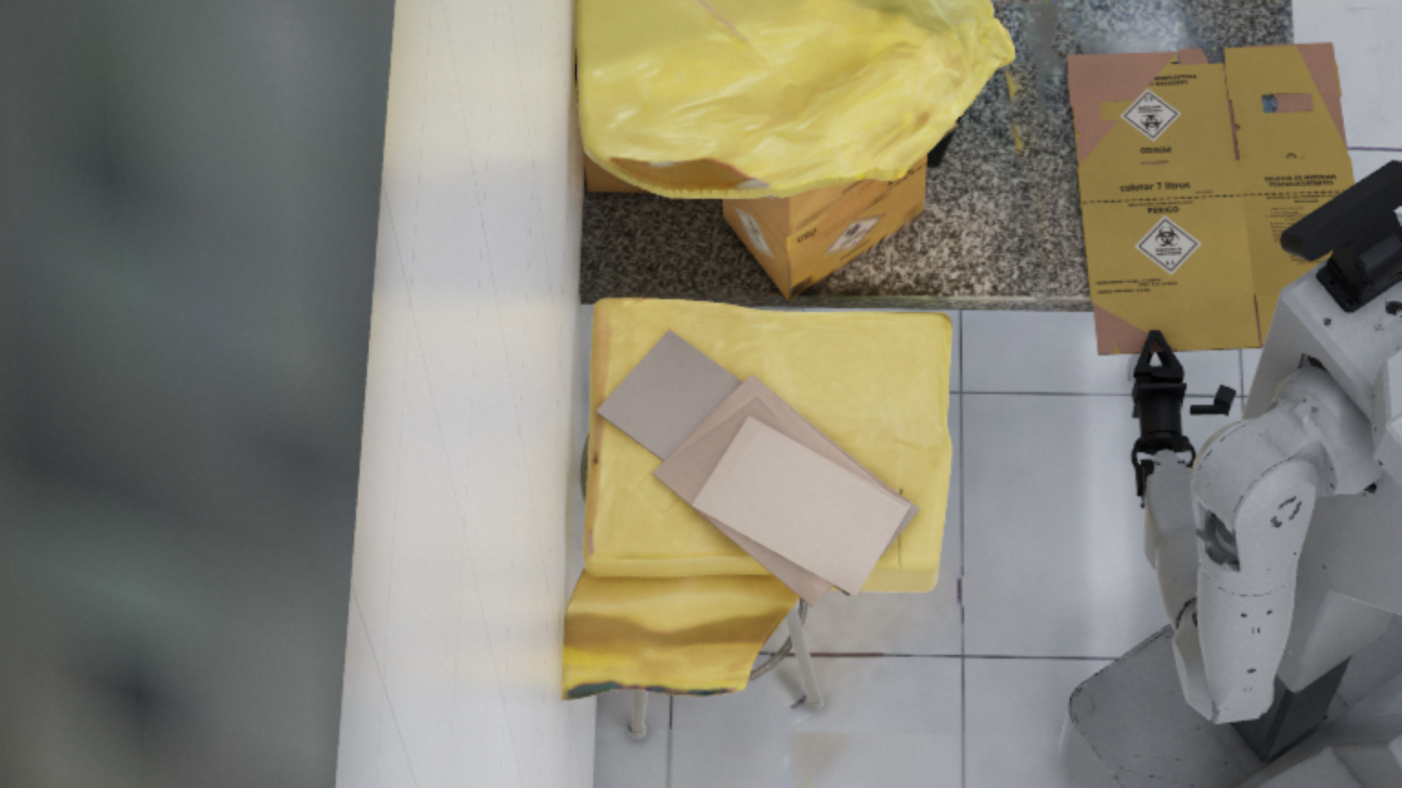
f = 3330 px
object length the beige cardboard sheet seen at (827, 500)	0.25 m
the brown cardboard sheet seen at (716, 431) camera distance	4.45 m
sensor-to-grey cardboard sheet seen at (667, 389) distance	4.48 m
camera-to-cardboard box seen at (902, 197) distance	4.58 m
